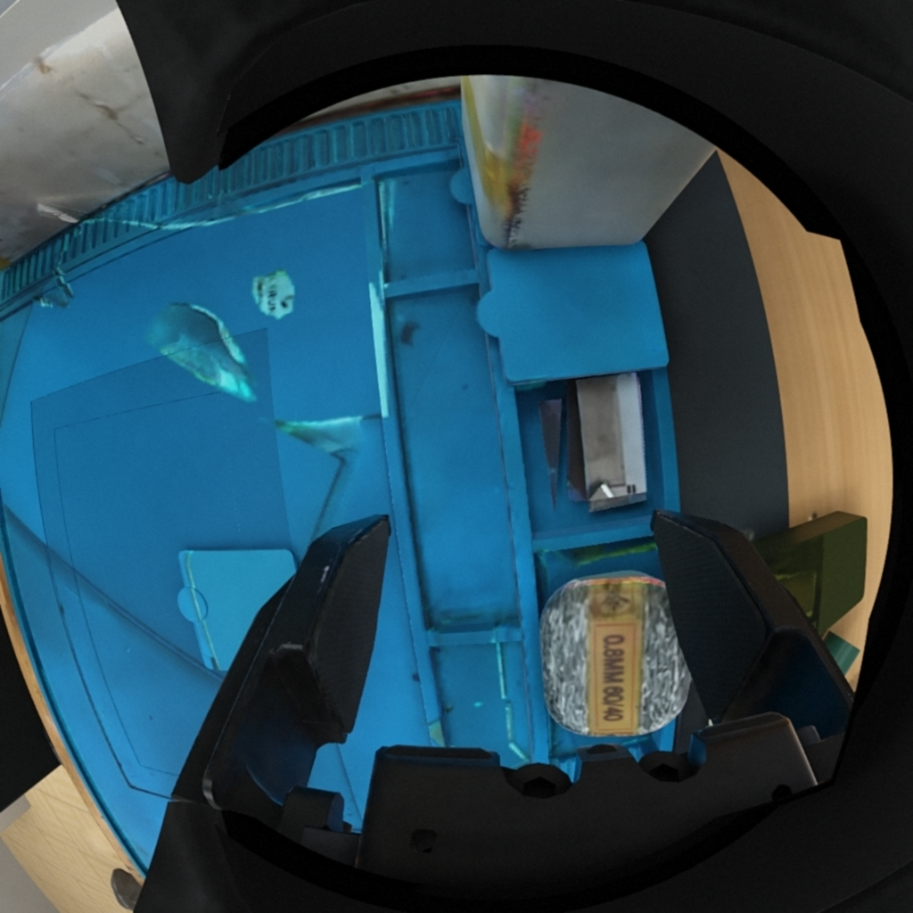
<question>Please tell me if, in the camera image, the end effector must shift up or down to be aimed at the thin dark blade at (553,426).</question>
<answer>Up.</answer>
<question>Please tell me if, in the camera image, the end effector must shift up or down to be aimed at the silver metal blade at (614,413).</question>
<answer>Up.</answer>
<question>Please tell me if, in the camera image, the end effector must shift up or down to be aimed at pixel (505,202).</question>
<answer>Up.</answer>
